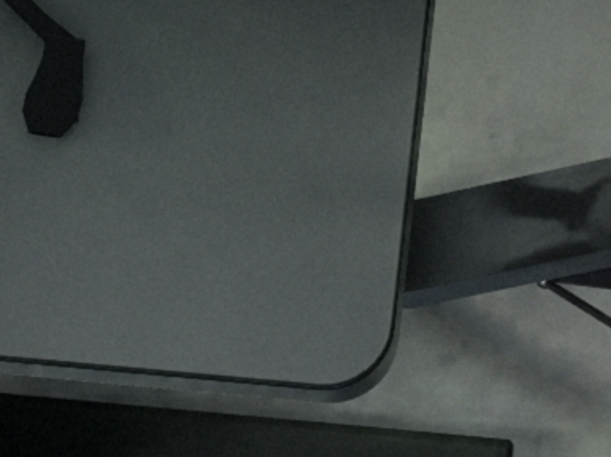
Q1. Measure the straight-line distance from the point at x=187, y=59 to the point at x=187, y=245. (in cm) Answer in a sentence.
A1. I'd say 5.2 centimeters.

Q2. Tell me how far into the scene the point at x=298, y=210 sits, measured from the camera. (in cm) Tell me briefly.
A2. Roughly 64.8 centimeters.

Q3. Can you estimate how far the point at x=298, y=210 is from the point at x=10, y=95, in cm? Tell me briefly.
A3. 8.5 centimeters

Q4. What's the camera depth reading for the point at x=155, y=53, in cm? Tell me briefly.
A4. Looks like 66.6 centimeters.

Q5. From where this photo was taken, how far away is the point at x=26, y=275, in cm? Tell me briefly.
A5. 65.1 centimeters.

